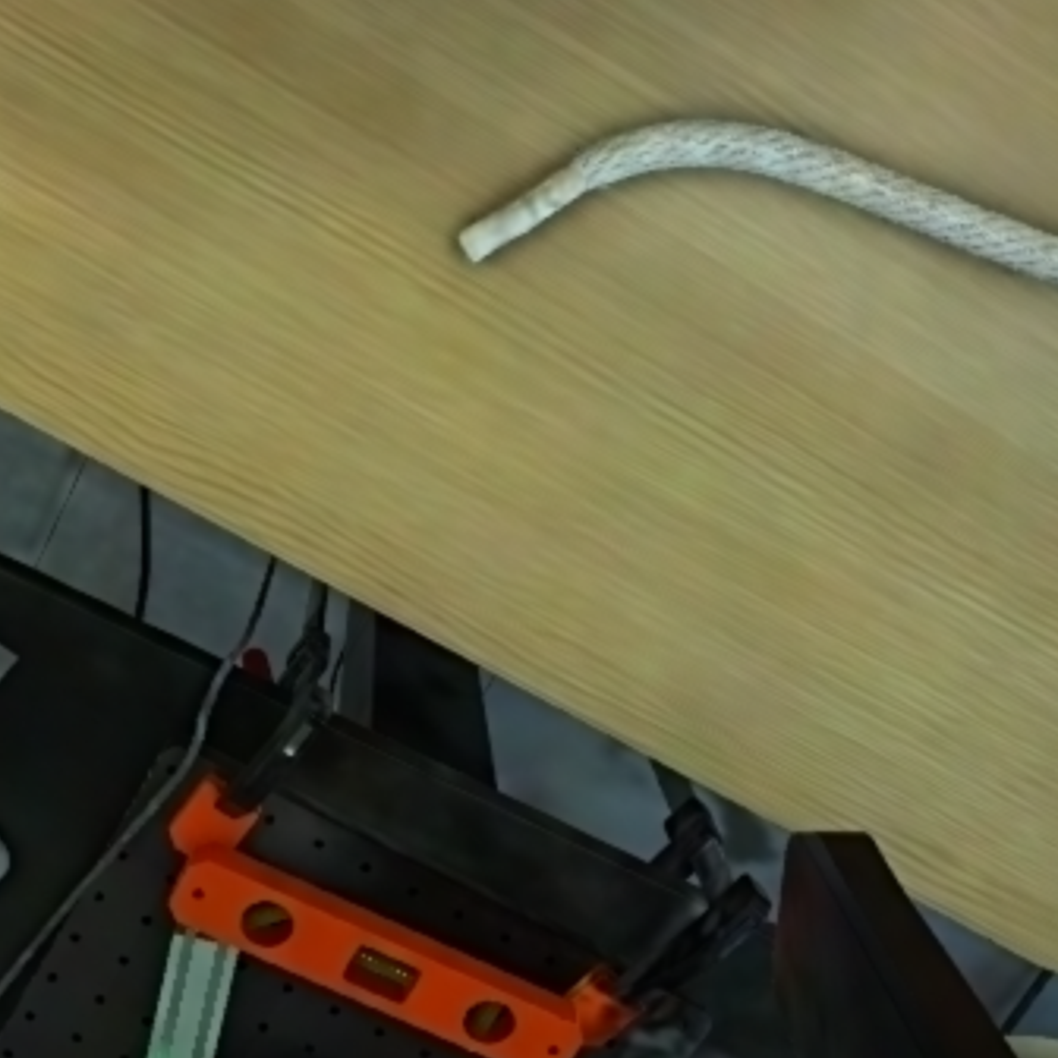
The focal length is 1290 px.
The estimated width of the spirit level is 3.9 cm.
From one end to the other, the spirit level is roughly 20.3 cm.
In this image, the depth of the spirit level is roughly 59.2 cm.
